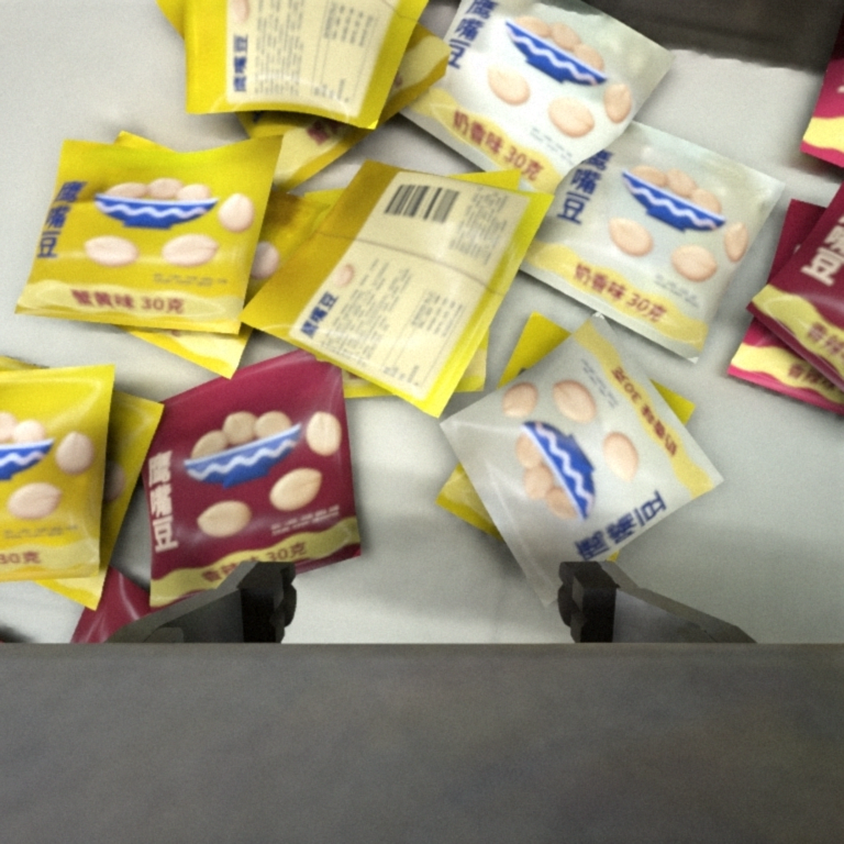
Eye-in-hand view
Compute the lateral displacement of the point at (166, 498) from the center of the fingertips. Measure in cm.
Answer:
It's 13.0 cm left.
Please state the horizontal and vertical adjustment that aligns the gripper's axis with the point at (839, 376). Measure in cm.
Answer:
To center the point at (839, 376) on the tool axis, the gripper moves 19.8 cm right and 6.0 cm up.
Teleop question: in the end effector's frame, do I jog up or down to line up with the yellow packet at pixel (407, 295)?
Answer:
To aim directly at the yellow packet at pixel (407, 295), the end effector must shift, in its own frame, up.
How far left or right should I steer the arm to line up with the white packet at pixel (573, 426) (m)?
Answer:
For the white packet at pixel (573, 426): 0.067 m right.
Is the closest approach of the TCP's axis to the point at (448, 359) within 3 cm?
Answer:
No
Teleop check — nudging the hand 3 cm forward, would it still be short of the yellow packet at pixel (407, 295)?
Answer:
Yes
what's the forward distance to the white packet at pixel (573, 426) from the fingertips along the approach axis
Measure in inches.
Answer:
Looks like 2.6 in.
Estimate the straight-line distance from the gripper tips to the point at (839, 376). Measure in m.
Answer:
0.221 m in a straight line.
